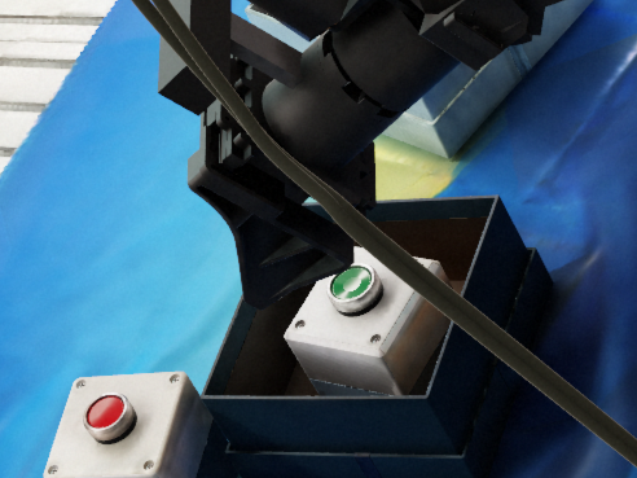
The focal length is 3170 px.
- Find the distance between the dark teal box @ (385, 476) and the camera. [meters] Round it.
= 1.8
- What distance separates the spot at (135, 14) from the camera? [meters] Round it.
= 2.1
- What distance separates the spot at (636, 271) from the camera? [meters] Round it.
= 1.8
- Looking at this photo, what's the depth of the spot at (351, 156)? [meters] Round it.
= 1.6
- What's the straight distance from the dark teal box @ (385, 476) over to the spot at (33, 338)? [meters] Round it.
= 0.3
